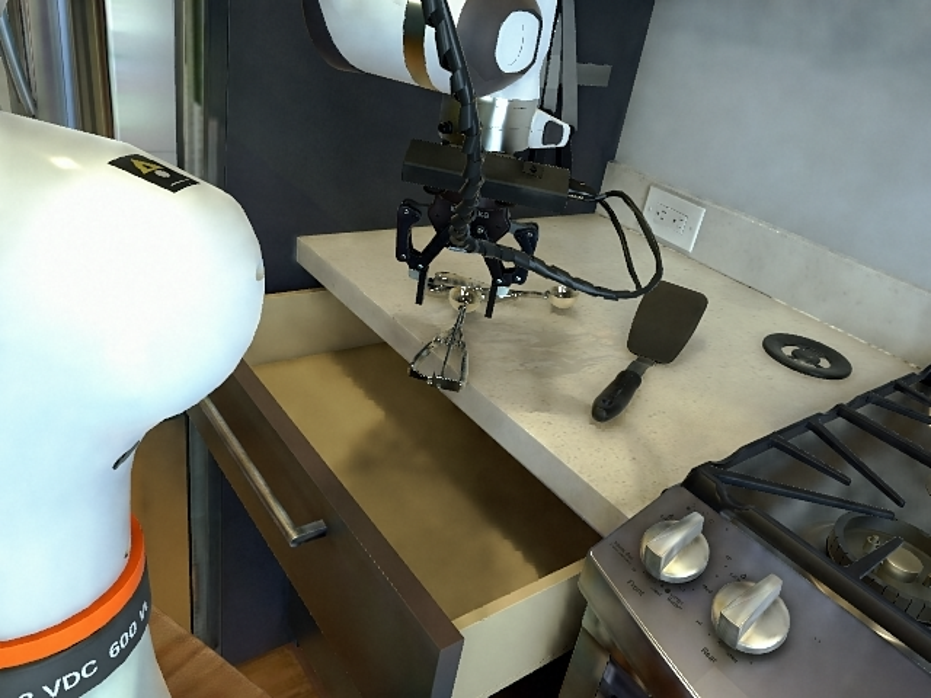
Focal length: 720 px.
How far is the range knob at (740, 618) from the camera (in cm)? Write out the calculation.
Real size: about 5.4 cm
Opposite edges: (712, 624), (788, 609)
Apparent size = sqrt((788 - 712)^2 + (624 - 609)^2) = 77 px
Depth = focal length * real size / apparent size = 720 * 5.4 / 77 = 50.5 cm
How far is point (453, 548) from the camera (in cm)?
81.4
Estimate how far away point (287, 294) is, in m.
1.061
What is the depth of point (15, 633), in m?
0.337
